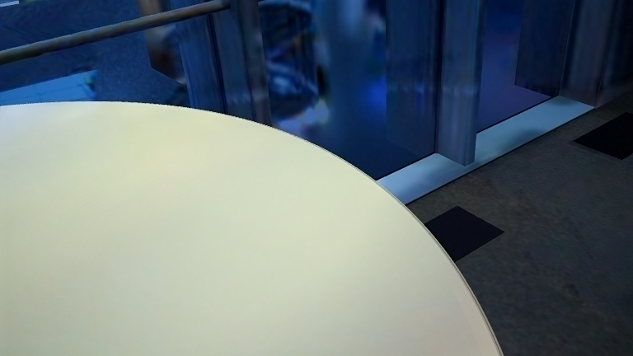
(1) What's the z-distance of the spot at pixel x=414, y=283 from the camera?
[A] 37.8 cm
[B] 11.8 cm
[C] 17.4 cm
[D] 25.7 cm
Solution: A
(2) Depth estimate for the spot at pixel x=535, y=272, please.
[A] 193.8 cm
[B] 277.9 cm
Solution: A
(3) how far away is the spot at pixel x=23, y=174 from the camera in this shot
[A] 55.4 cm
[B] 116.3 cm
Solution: A
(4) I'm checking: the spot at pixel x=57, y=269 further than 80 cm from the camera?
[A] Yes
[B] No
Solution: B
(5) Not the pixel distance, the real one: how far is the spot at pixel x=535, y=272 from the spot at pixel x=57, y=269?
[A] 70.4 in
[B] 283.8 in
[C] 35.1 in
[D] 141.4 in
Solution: A
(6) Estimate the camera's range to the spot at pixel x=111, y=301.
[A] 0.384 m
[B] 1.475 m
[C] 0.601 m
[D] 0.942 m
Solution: A
